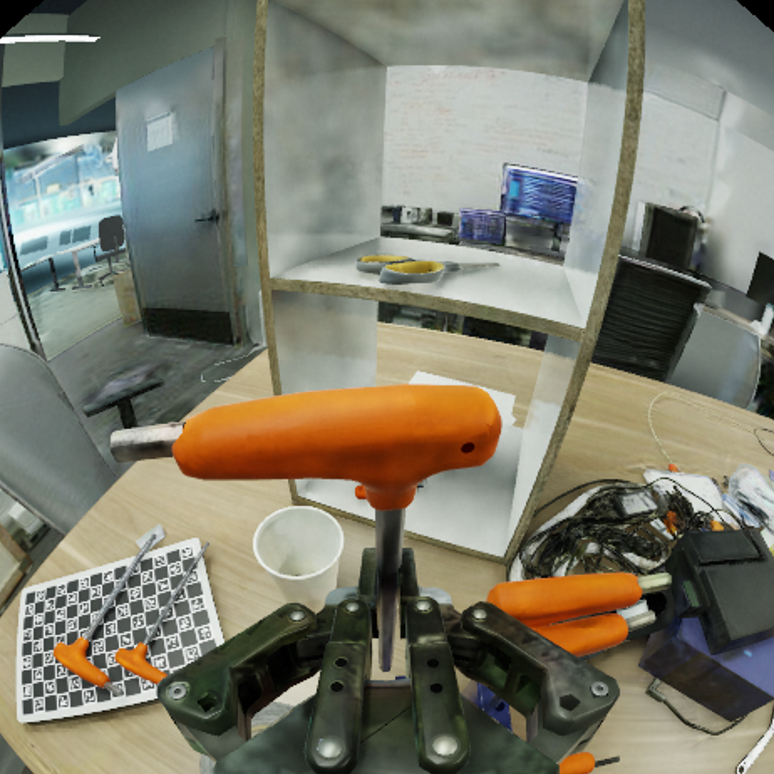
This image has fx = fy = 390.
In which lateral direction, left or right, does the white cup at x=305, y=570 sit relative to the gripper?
Left
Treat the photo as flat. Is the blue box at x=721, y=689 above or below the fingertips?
Below
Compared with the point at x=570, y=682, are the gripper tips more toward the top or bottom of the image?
Top
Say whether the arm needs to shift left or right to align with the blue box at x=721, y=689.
Right
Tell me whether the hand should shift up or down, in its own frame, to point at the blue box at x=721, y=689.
Down
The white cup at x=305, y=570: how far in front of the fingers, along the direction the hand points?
23.1 centimeters
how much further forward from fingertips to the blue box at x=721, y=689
2.0 centimeters
